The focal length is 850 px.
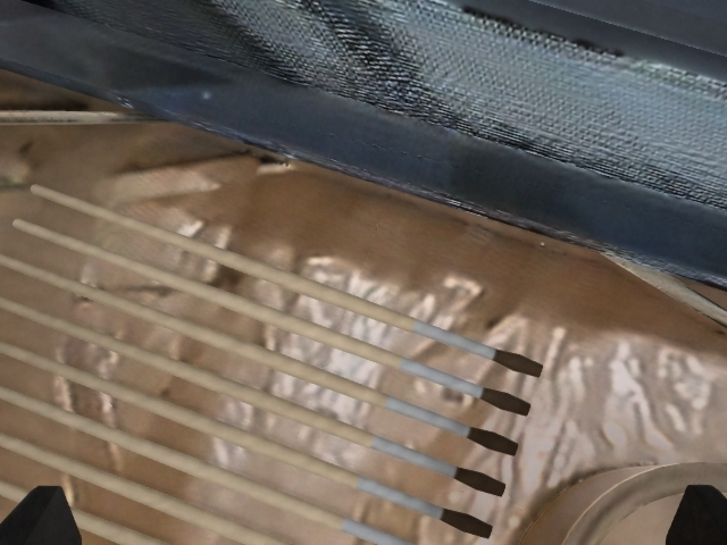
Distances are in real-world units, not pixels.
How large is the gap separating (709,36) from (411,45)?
82mm

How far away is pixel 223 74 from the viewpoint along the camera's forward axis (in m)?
0.279

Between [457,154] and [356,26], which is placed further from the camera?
[457,154]

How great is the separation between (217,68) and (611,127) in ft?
0.418

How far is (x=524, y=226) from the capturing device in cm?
27.6

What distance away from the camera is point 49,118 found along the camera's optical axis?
288 mm

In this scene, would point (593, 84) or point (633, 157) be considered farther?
point (633, 157)

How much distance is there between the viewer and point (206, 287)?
272 mm

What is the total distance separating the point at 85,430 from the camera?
261 millimetres

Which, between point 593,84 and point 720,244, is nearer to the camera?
point 593,84

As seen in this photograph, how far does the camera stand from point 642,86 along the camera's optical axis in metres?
0.219

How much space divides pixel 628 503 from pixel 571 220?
0.090 m

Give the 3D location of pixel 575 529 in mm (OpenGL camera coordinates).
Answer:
(55, -67, -219)

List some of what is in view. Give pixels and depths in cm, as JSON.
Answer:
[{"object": "pale brush", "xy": [261, 494], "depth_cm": 25.5}]

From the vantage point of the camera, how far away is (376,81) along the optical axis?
260mm

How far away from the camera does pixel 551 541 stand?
0.752 feet

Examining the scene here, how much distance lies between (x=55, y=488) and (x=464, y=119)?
190 mm

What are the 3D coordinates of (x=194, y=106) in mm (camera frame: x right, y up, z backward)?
(-55, 55, -278)
